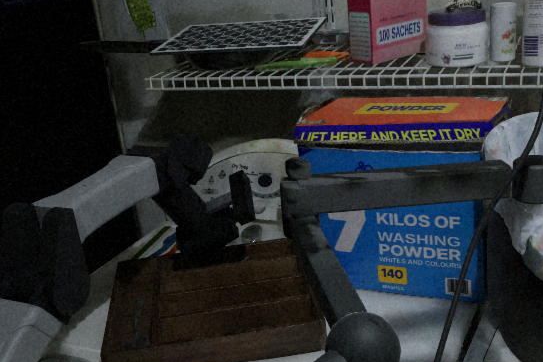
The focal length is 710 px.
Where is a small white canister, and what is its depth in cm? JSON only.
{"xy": [499, 50], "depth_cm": 119.2}
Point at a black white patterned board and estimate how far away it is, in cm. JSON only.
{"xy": [222, 41], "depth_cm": 134.5}
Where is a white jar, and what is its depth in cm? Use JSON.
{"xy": [444, 49], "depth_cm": 118.6}
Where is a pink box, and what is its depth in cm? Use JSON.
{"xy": [392, 11], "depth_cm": 127.3}
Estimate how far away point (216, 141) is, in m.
1.763
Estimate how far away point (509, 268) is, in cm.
89.2
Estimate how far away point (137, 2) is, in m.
1.300
